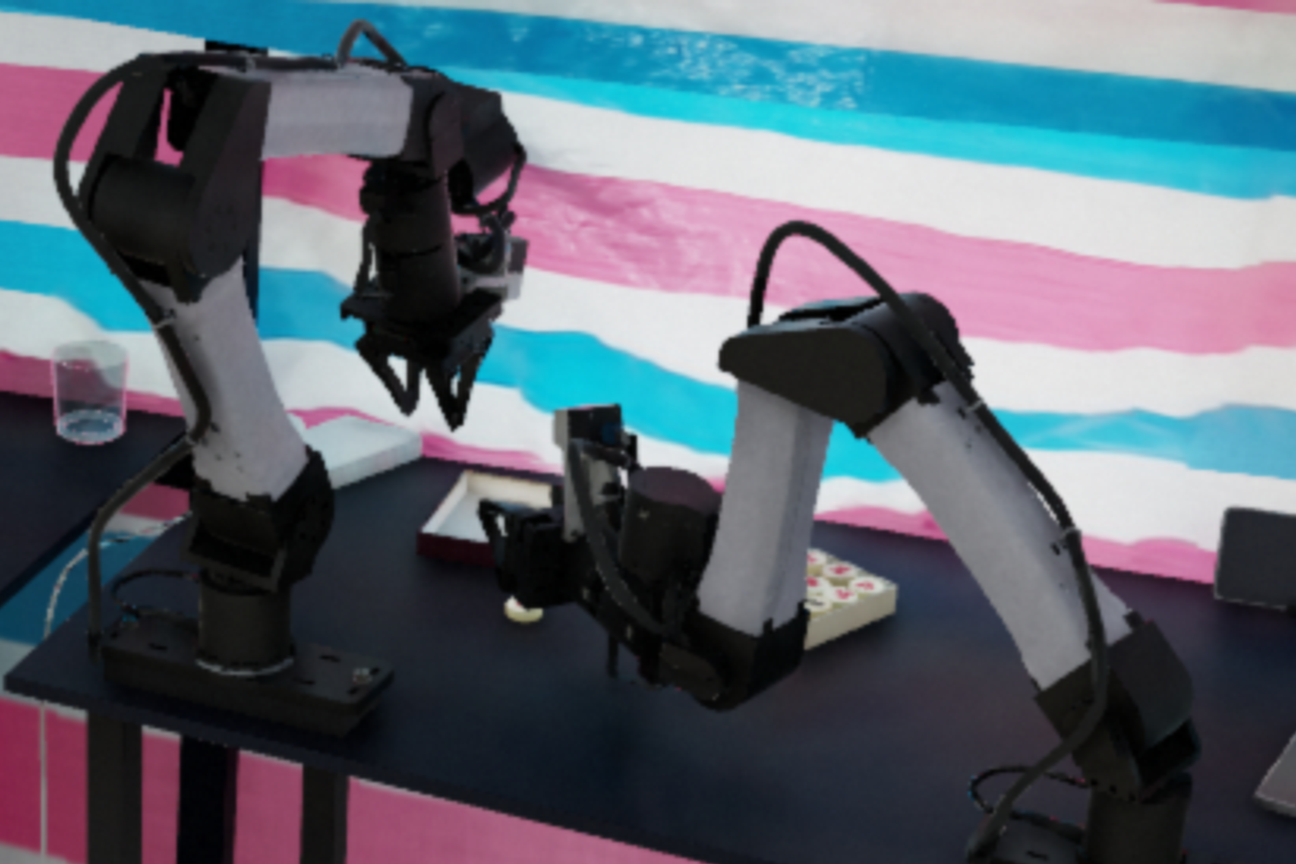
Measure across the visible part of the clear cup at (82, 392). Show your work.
Actual size ≈ 5.5 cm
Endpoints: (54, 392), (125, 392)
Apparent size = 125 − 54 = 71 px
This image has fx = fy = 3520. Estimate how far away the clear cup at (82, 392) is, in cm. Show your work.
Depth = focal length × actual size / apparent size = 3520 × 5.5 / 71 = 272.7 cm
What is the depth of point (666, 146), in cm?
264.2
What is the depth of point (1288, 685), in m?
2.52
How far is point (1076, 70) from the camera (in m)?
2.49
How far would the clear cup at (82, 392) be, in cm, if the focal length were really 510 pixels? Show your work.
Depth = focal length × actual size / apparent size = 510 × 5.5 / 71 = 39.5 cm
